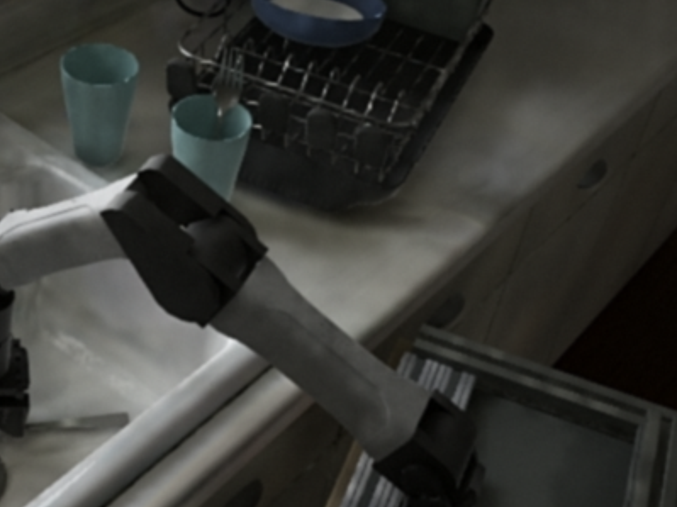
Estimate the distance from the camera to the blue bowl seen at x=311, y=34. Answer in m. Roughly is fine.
1.4 meters
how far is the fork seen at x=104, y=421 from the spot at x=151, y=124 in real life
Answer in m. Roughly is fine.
0.4 meters
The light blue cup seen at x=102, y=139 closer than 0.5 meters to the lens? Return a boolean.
False
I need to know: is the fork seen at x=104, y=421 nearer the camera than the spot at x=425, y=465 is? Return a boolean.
False
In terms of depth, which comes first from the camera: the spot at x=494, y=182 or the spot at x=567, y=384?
The spot at x=567, y=384
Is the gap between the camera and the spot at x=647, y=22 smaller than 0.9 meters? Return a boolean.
False
